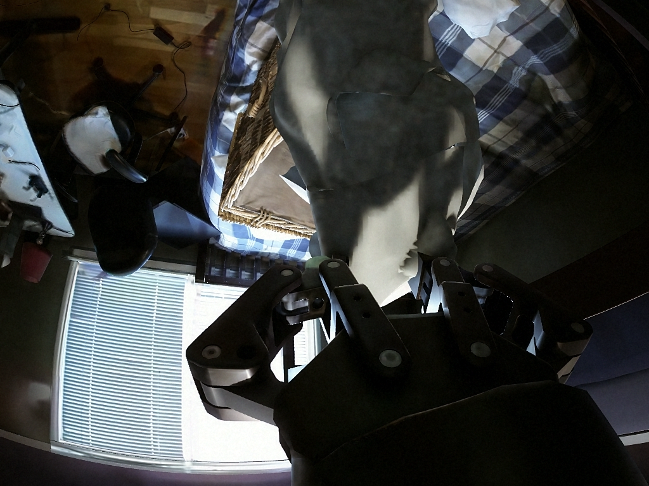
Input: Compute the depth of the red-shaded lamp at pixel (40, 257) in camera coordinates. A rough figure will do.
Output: 126 centimetres
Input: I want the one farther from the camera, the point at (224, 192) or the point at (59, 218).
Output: The point at (59, 218)
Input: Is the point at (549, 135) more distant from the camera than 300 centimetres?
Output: Nope
